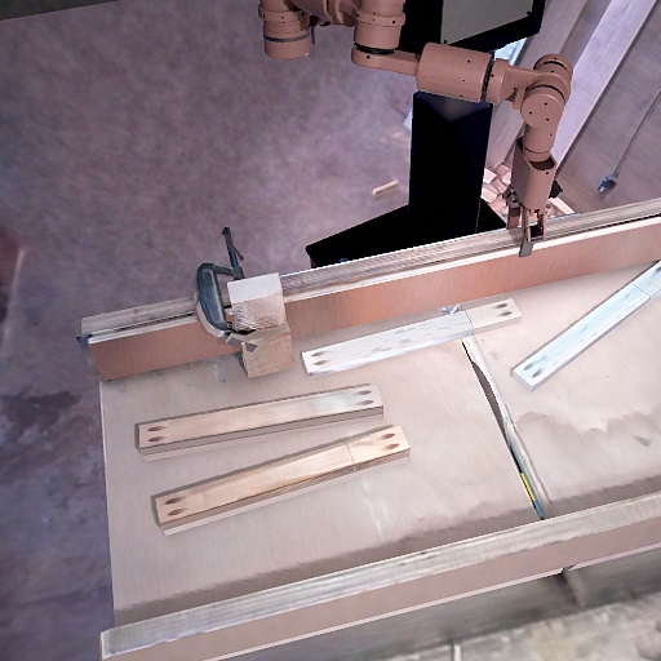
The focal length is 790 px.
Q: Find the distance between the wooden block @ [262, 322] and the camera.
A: Approx. 4.2 ft
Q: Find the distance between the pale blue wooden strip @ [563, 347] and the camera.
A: Approx. 4.4 ft
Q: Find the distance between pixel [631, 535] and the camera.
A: Approx. 3.6 ft
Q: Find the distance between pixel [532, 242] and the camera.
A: Approx. 4.4 ft
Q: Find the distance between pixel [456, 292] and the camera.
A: Approx. 4.6 ft
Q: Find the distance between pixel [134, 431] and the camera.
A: Approx. 4.3 ft
